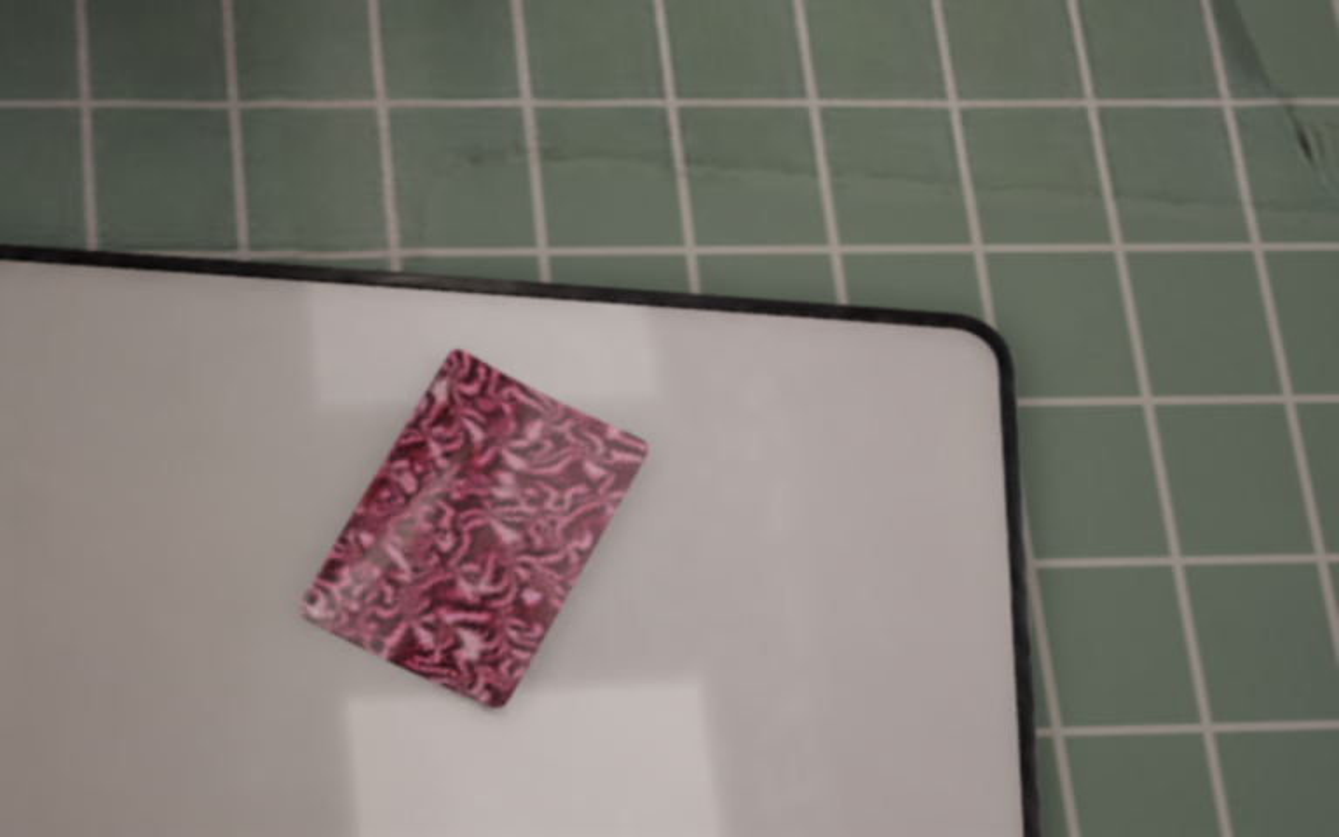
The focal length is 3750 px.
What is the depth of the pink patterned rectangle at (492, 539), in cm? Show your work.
True size ~ 5.6 cm
Edge pixels: (375, 474), (573, 585)
Apparent size = sqrt((573 - 375)**2 + (585 - 474)**2) = 227 px
Distance from the camera = focal length * true size / apparent size = 3750 * 5.6 / 227 = 92.5 cm
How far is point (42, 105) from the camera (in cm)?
96.7
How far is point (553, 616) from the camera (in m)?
0.907
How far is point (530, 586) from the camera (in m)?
0.911
